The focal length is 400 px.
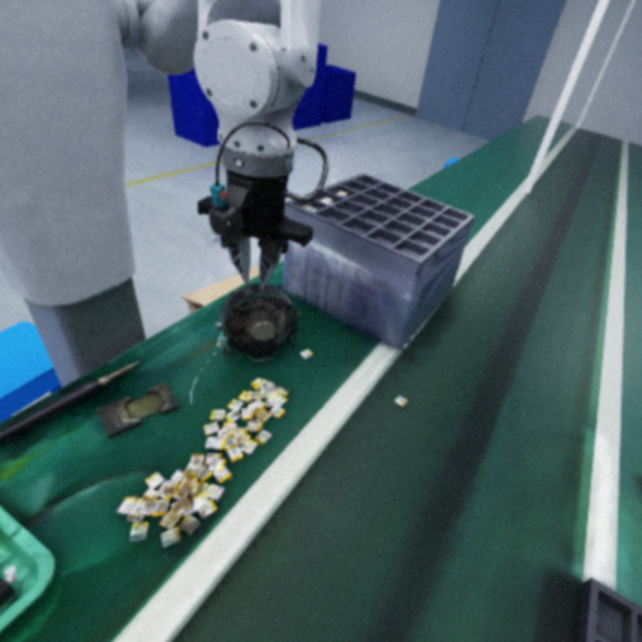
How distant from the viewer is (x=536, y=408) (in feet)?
2.294

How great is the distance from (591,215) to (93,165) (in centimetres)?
174.0

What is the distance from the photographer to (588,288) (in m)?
1.049

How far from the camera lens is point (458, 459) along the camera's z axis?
0.613 meters

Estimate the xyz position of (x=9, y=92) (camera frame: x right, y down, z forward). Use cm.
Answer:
(-30.9, -23.7, 46.8)

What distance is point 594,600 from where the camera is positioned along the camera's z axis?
0.446m

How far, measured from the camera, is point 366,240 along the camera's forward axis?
27.58 inches

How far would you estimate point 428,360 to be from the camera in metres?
0.780

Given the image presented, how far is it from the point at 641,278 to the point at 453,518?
1107 mm

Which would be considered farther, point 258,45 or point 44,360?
point 44,360

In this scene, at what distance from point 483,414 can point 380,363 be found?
20.8 cm

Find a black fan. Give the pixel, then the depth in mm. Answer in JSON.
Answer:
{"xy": [257, 332], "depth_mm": 693}

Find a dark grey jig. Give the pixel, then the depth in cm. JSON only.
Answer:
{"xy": [125, 417], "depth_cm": 63.0}

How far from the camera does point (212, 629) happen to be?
455mm

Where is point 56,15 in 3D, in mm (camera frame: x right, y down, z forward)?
(-266, -321, 465)

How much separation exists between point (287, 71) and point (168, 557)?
1.734 feet

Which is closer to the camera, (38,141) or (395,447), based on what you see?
(38,141)

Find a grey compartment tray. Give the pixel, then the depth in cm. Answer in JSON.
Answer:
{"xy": [390, 227], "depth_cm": 77.8}

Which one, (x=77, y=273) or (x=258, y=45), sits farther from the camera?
(x=77, y=273)

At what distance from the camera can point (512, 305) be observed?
953 millimetres
